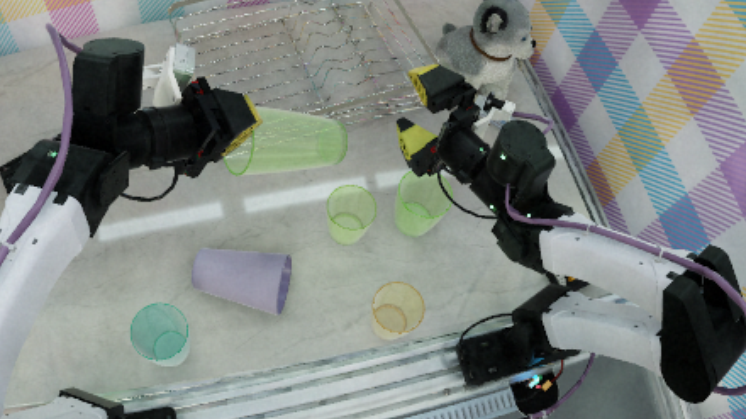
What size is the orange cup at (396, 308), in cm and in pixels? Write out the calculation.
True size ≈ 8.3 cm
Opposite edges: (373, 332), (415, 290)
Size in pixels = √((415 - 373)² + (332 - 290)²) = 59 px
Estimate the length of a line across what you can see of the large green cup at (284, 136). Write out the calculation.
True size ≈ 7.2 cm
Opposite edges: (282, 110), (287, 171)
Size in pixels = √((287 - 282)² + (171 - 110)²) = 61 px
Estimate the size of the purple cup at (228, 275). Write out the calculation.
True size ≈ 14.9 cm
Opposite edges: (191, 269), (289, 286)
Size in pixels = √((289 - 191)² + (286 - 269)²) = 99 px
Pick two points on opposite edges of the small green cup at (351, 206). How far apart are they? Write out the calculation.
True size ≈ 8.7 cm
Opposite edges: (351, 185), (351, 243)
Size in pixels = 243 - 185 = 58 px
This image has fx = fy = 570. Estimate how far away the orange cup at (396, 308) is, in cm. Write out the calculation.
Distance from the camera = focal length · true size / size in pixels = 570 · 8.3 / 59 = 80.2 cm
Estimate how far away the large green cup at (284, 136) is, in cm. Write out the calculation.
Distance from the camera = focal length · true size / size in pixels = 570 · 7.2 / 61 = 67.3 cm
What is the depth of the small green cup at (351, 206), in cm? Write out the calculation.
Distance from the camera = focal length · true size / size in pixels = 570 · 8.7 / 58 = 85.5 cm
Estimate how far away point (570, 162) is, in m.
1.024
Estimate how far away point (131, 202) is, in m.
0.898
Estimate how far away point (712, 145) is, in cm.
68.6
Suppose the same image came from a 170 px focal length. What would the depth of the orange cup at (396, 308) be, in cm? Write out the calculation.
Distance from the camera = focal length · true size / size in pixels = 170 · 8.3 / 59 = 23.9 cm
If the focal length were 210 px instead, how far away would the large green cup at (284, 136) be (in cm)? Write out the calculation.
Distance from the camera = focal length · true size / size in pixels = 210 · 7.2 / 61 = 24.8 cm
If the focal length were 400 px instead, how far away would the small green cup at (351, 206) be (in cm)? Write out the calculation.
Distance from the camera = focal length · true size / size in pixels = 400 · 8.7 / 58 = 60.0 cm
